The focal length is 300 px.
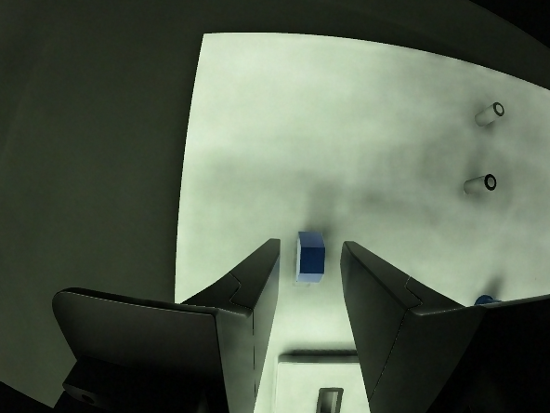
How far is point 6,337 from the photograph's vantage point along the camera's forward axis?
0.451 feet

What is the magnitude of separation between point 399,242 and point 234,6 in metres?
0.16

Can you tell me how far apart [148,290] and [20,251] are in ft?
0.33

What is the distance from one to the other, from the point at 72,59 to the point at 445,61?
0.23 metres

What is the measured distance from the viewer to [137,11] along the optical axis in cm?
15.2

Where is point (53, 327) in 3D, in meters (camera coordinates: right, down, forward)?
(-0.135, 0.074, 0.137)

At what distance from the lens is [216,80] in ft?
0.46

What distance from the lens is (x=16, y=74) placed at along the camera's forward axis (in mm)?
153

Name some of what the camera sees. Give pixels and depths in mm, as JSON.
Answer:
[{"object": "blue block", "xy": [316, 256], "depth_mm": 106}]

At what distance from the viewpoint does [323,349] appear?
0.419 ft

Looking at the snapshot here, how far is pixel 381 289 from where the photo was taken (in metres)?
0.07

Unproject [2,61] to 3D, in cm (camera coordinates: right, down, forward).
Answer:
(-22.7, -12.0, 15.5)

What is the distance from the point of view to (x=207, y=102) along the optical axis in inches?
5.45

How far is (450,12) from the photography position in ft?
0.48

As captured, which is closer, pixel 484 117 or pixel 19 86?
pixel 484 117

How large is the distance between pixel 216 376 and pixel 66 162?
6.41 inches

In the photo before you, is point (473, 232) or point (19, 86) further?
point (19, 86)
